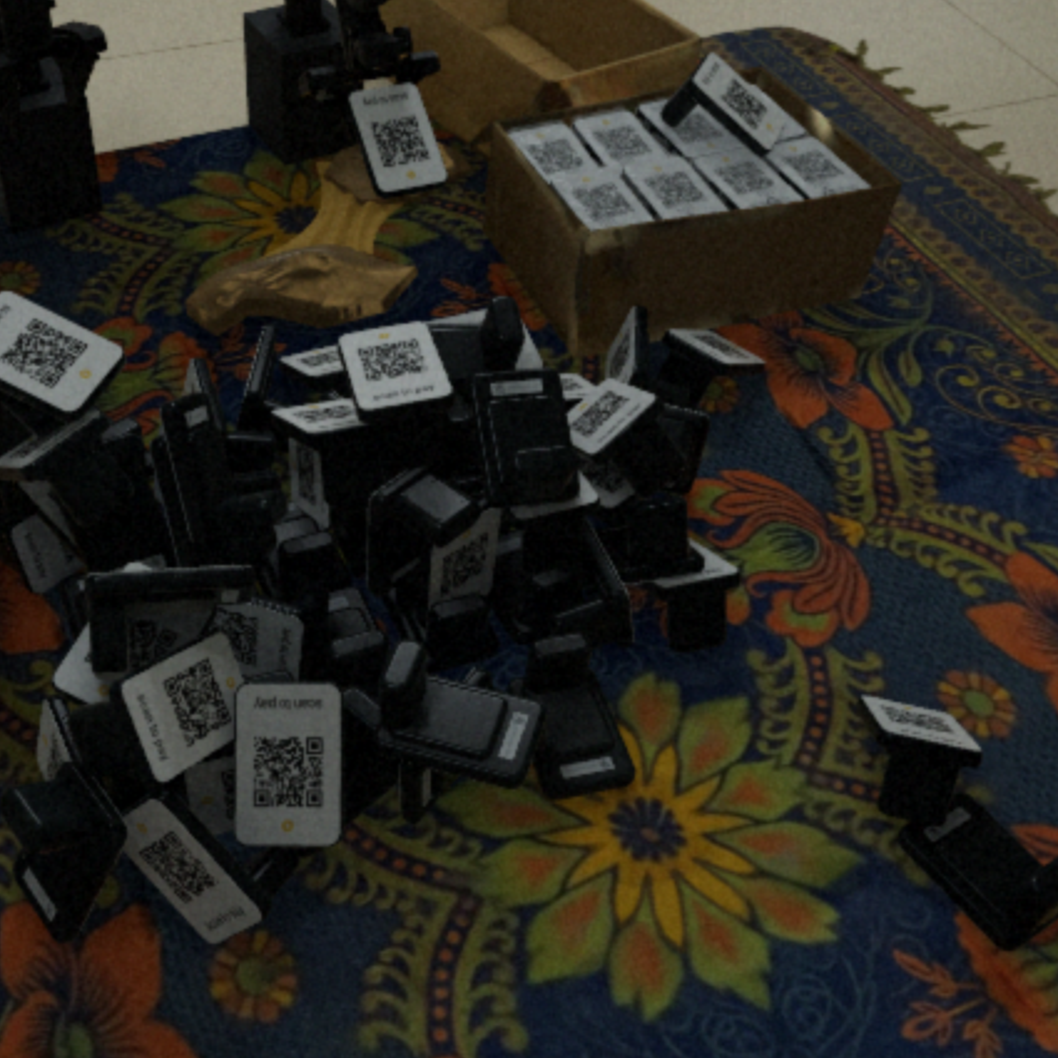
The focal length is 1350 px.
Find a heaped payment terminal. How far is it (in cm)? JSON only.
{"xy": [583, 725], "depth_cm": 142.5}
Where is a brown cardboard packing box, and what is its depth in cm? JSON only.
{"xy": [733, 272], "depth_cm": 186.0}
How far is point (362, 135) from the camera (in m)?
1.763
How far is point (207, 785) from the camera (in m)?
1.278
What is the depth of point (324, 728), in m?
1.247
